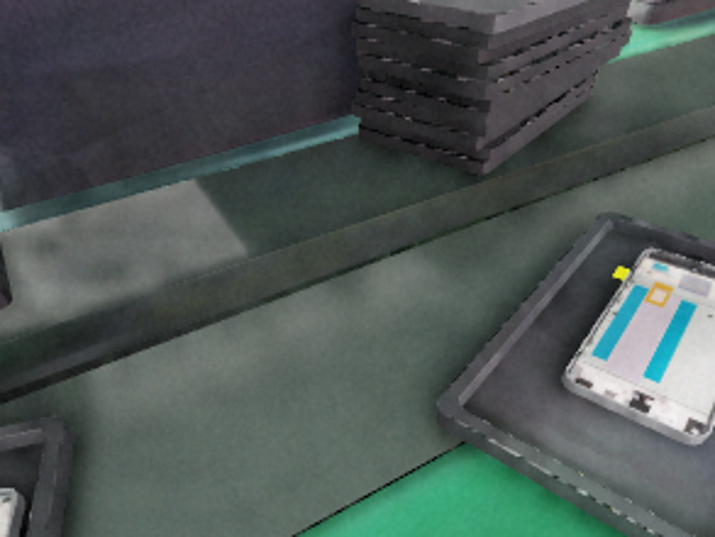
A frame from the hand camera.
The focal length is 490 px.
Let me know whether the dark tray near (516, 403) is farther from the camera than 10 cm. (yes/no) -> yes
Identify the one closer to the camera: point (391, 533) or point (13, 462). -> point (391, 533)
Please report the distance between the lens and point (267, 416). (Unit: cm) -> 27.2
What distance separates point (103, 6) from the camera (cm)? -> 46.8
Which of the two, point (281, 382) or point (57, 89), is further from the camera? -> point (57, 89)
